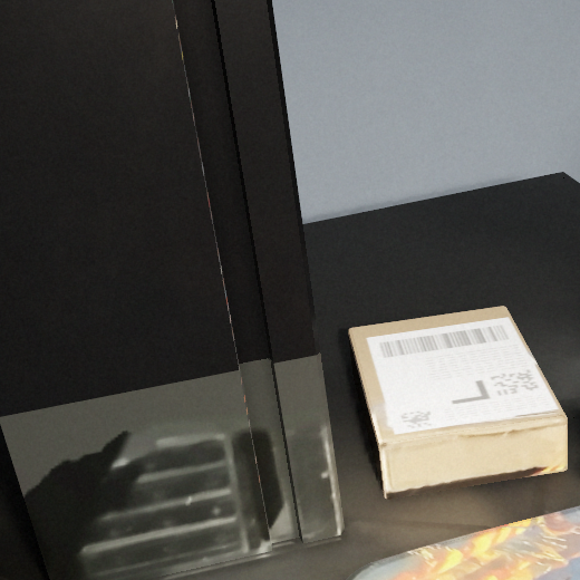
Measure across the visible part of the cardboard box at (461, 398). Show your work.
Actual size ≈ 12.9 cm
Endpoints: (363, 414), (548, 384)
Size in pixels = √((548 − 363)² + (414 − 384)²) = 187 px
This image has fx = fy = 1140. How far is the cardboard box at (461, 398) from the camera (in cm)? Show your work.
Depth = focal length × actual size / size in pixels = 1140 × 12.9 / 187 = 78.6 cm
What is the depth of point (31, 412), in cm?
62.4
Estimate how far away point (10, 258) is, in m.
0.579
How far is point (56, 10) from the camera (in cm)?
52.8
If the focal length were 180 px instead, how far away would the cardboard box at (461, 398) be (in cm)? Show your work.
Depth = focal length × actual size / size in pixels = 180 × 12.9 / 187 = 12.4 cm
